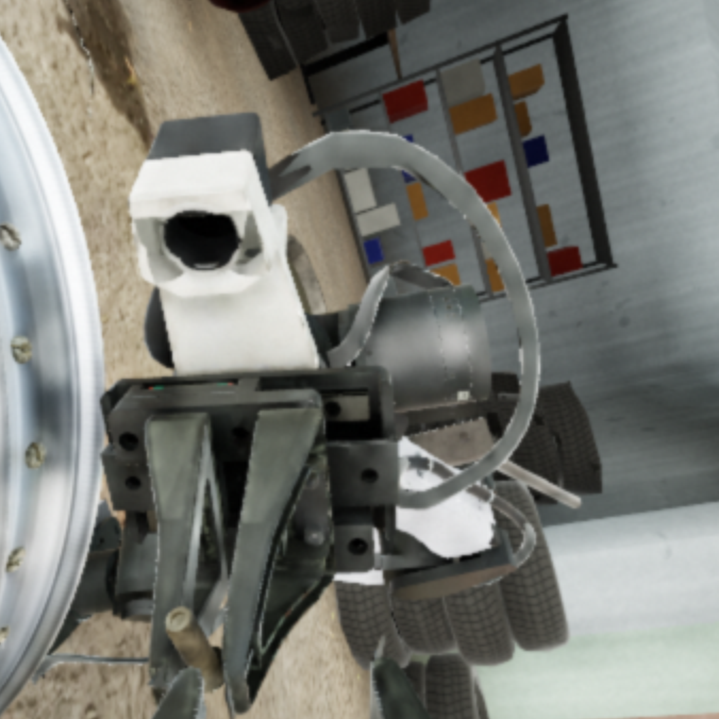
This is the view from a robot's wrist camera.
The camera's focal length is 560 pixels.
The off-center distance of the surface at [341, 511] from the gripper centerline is 0.017 m right.
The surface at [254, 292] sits 0.108 m from the gripper's fingertips.
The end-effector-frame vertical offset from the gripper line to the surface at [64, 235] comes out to 0.049 m up.
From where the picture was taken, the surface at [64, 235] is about 0.215 m away.
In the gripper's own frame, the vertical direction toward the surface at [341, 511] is down.
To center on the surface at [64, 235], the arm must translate left.
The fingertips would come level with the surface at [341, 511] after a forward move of 0.094 m.
